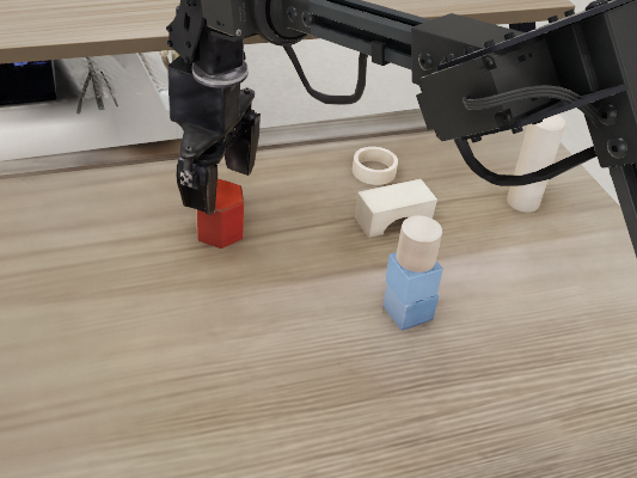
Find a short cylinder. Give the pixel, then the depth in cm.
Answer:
(416, 231), 58.6 cm

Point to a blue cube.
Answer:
[405, 288]

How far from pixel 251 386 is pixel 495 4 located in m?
0.425

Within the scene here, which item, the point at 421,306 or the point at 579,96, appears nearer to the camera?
the point at 579,96

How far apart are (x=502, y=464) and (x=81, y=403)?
27.9cm

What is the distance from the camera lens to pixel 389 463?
1.772 ft

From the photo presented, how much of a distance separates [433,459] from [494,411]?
0.062 meters

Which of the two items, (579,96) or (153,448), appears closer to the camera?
(579,96)

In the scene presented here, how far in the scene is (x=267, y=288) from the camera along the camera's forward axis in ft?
2.131

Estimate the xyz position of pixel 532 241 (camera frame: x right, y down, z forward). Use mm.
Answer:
(182, 3, 718)

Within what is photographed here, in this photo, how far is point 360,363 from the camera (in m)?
0.600

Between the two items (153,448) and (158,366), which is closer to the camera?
(153,448)

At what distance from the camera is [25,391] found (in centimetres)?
55.8

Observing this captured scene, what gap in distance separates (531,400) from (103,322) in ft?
1.020

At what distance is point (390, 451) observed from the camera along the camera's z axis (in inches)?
21.54

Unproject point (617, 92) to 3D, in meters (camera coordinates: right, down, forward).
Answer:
(0.114, -0.056, 0.322)

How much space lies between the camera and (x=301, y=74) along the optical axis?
539mm

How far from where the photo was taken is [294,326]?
62.2 cm

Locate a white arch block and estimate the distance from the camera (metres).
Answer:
[397,203], 0.698 metres

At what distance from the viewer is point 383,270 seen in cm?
67.6
